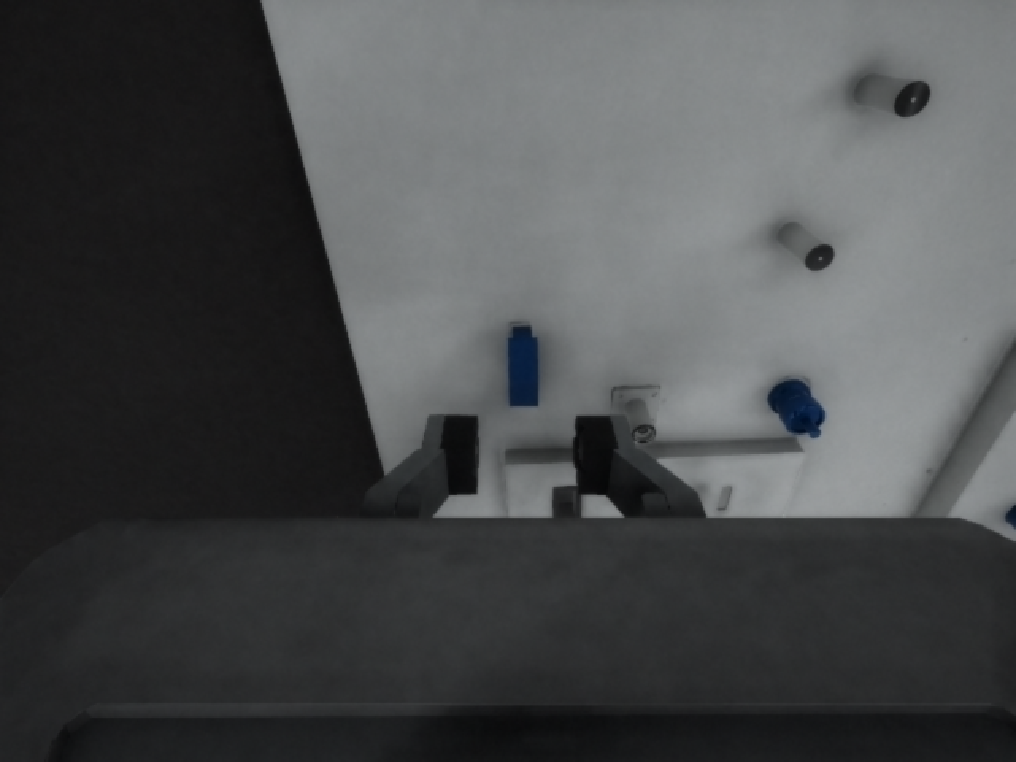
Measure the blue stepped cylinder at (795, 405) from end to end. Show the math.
Physical span: about 2.3 cm
Edges: (779, 384), (818, 436)
Span in the image = sqrt((818 - 779)^2 + (436 - 384)^2) = 65 px
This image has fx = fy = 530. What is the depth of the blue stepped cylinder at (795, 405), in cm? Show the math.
Distance = focal length * physical span / span in the image = 530 * 2.3 / 65 = 18.8 cm
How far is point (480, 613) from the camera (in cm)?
9.3
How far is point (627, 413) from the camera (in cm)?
19.4
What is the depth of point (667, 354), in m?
0.19
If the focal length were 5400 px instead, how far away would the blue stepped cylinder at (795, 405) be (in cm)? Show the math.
Distance = focal length * physical span / span in the image = 5400 * 2.3 / 65 = 191.1 cm
